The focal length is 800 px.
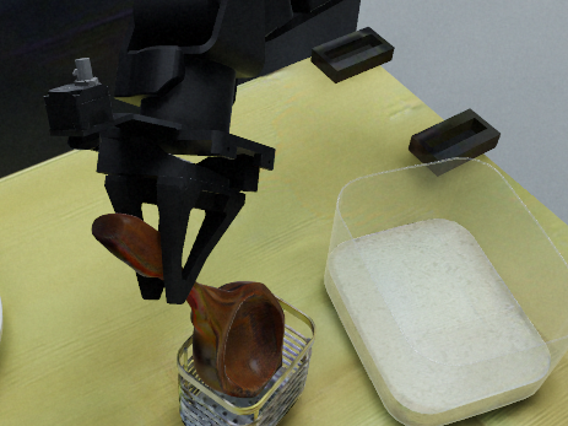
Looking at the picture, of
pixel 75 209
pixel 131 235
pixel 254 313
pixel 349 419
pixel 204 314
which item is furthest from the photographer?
pixel 75 209

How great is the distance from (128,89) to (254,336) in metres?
0.22

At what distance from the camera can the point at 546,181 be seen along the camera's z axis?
6.386 feet

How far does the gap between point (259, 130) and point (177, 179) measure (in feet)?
1.50

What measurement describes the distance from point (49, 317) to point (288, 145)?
32.6cm

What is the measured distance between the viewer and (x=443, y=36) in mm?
2307

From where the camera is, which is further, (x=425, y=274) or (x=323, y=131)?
(x=323, y=131)

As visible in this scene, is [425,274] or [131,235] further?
[425,274]

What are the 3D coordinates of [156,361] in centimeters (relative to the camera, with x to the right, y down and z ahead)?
(-11.2, 13.0, 69.6)

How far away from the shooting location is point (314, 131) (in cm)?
90.7

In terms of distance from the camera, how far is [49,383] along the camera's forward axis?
67.3cm

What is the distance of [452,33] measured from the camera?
2.32 m

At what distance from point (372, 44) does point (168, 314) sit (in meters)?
0.47

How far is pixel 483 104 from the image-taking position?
2.12 metres

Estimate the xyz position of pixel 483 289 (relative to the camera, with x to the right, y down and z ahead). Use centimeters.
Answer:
(18.2, 6.9, 73.7)

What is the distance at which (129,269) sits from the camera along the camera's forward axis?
0.76m

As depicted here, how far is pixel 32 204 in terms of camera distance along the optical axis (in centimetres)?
80.3
